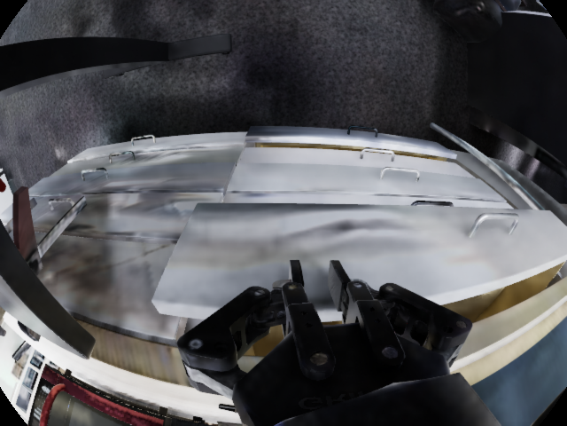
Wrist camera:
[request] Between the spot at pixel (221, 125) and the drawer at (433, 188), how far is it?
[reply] 0.779 meters
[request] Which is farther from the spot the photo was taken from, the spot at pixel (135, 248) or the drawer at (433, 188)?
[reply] the drawer at (433, 188)
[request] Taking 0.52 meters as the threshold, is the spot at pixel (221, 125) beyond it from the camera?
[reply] yes
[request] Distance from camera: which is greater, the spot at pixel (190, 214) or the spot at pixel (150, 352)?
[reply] the spot at pixel (190, 214)
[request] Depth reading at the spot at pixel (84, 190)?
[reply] 0.416 meters
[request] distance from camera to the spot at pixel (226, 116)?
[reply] 0.832 meters
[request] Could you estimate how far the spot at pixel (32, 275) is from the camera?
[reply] 0.064 meters
